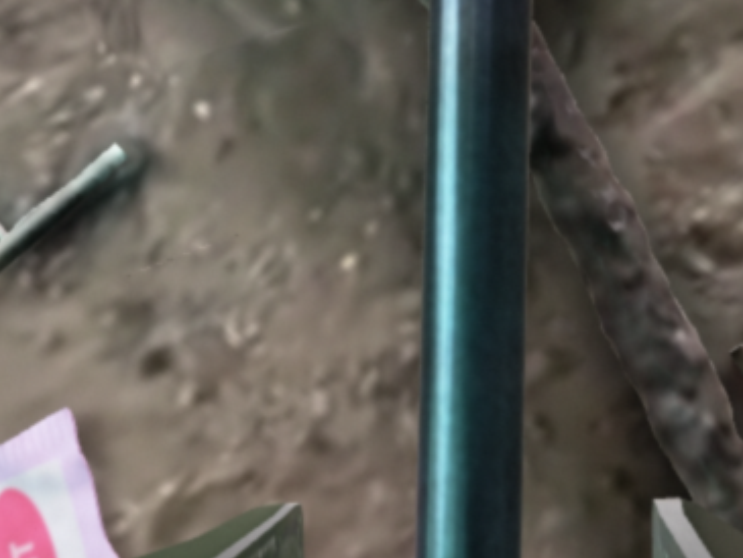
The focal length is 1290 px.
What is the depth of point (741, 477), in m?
0.238
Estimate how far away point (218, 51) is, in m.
0.258
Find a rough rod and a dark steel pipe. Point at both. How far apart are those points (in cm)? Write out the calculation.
Rough rod: pixel (587, 192), depth ≈ 24.4 cm
Dark steel pipe: pixel (473, 172), depth ≈ 22.2 cm
Offset in the image plane ≈ 2.0 cm
Depth offset = 24.4 - 22.2 = 2.2 cm
Straight-line distance = sqrt(offset in the image plane^2 + depth offset^2) = sqrt(2.0^2 + 2.2^2) = 3.0 cm
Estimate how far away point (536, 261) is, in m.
0.257
